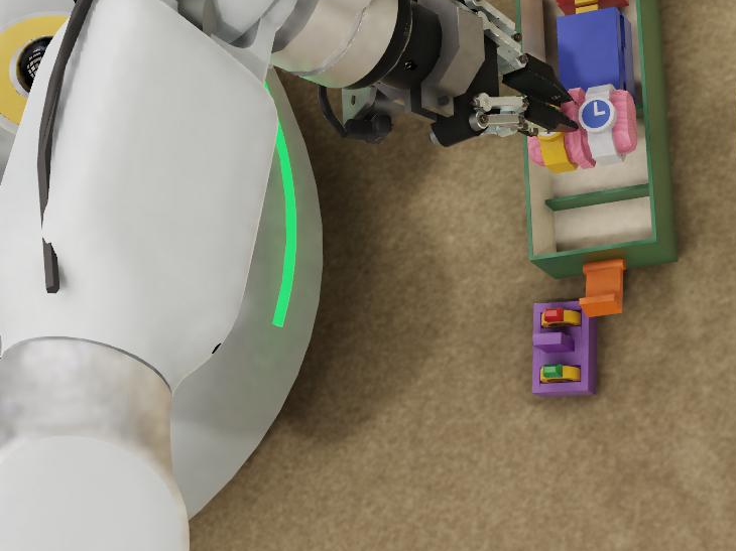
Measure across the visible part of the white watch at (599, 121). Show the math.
Physical size ≈ 5.1 cm
Edge pixels: (594, 86), (606, 165)
Apparent size = √((606 − 594)² + (165 − 86)²) = 80 px
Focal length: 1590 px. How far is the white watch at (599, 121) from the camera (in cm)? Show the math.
Depth = focal length × physical size / apparent size = 1590 × 5.1 / 80 = 101.4 cm
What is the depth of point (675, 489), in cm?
104.2
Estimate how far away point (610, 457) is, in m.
1.062
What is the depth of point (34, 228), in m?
0.638
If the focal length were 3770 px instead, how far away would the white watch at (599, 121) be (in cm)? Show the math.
Depth = focal length × physical size / apparent size = 3770 × 5.1 / 80 = 240.3 cm
